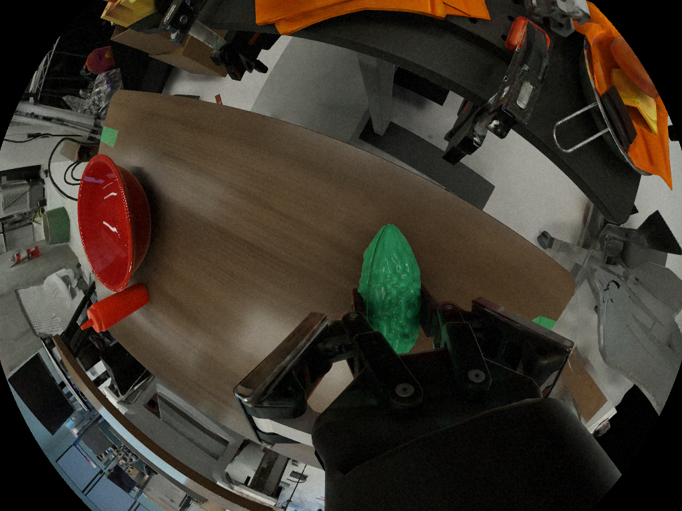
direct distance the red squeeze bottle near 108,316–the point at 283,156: 26.9 cm
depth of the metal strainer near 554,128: 9.4 cm
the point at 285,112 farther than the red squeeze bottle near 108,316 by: 44.5 cm
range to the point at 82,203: 18.5 cm
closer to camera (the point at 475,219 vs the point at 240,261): the point at 475,219
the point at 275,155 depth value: 18.3 cm
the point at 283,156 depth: 18.2 cm
